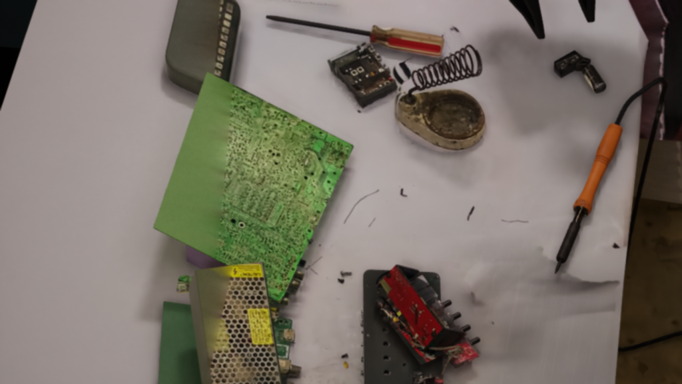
**Question:** Find the real distance, not the image one, between the large light green circuit board at <262, 202> and the metal power supply at <239, 356>. Give it in feet.
**Answer:** 0.7

**Question:** Which is closer to the camera if you compare the red circuit board assembly and the black soldering iron cable at <640, 189>?
**Answer:** red circuit board assembly

**Question:** Distance between the soldering iron stand at <459, 129> and the small dark circuit module at <367, 71> please
Give it in feet.
**Answer:** 0.4

